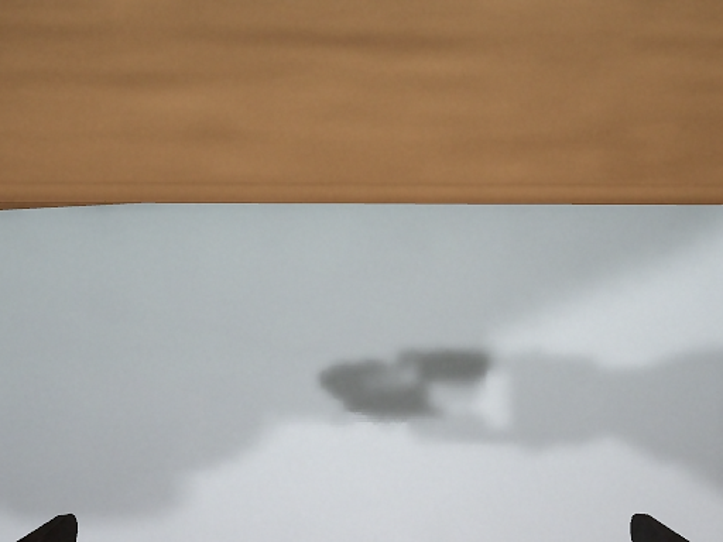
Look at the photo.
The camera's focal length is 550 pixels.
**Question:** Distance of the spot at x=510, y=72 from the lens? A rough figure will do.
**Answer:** About 0.07 meters.

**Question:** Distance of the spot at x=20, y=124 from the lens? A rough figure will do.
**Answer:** About 0.07 meters.

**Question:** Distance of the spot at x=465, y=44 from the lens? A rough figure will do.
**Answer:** About 0.07 meters.

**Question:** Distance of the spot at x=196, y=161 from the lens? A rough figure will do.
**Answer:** About 0.08 meters.

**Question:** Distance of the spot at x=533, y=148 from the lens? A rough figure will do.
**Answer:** About 0.08 meters.

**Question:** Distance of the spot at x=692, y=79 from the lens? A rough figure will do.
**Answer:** About 0.07 meters.

